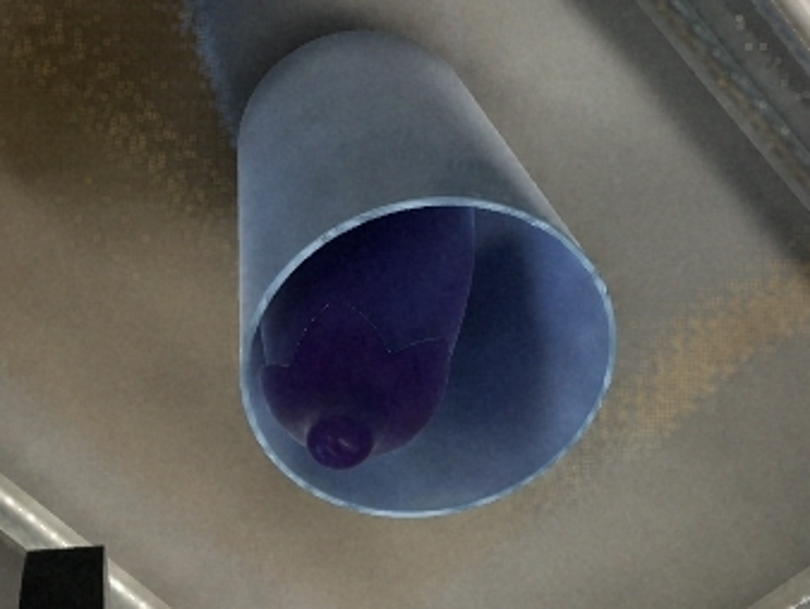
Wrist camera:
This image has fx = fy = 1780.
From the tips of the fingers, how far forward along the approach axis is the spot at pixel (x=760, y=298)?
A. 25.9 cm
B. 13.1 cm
B.

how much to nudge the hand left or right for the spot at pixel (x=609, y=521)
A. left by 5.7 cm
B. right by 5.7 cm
B.

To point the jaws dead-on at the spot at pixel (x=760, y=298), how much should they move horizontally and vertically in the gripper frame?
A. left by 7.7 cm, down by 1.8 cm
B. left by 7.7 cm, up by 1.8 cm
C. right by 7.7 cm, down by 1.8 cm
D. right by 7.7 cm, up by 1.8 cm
C.

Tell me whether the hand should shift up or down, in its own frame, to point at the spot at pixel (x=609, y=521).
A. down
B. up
A.

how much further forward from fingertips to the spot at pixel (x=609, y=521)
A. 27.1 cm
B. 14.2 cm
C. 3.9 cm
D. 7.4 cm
B.

